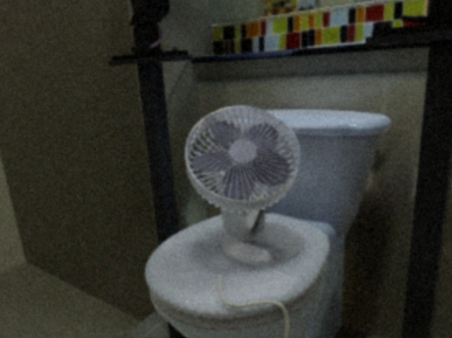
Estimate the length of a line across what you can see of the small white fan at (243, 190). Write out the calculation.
Physical size ≈ 31.3 cm
Edges: (241, 105), (246, 262)
Size in pixels = sqrt((246 - 241)^2 + (262 - 105)^2) = 157 px
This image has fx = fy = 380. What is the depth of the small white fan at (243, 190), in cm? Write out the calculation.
Depth = focal length * physical size / size in pixels = 380 * 31.3 / 157 = 75.8 cm
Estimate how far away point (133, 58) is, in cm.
89.7
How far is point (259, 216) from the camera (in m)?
0.815
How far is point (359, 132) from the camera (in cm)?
84.3
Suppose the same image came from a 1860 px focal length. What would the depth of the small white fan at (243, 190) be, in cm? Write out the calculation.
Depth = focal length * physical size / size in pixels = 1860 * 31.3 / 157 = 370.8 cm
